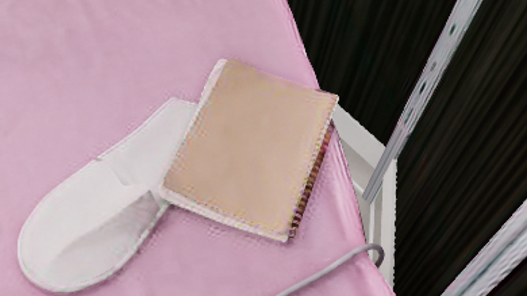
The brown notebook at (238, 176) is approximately 155 mm in width.
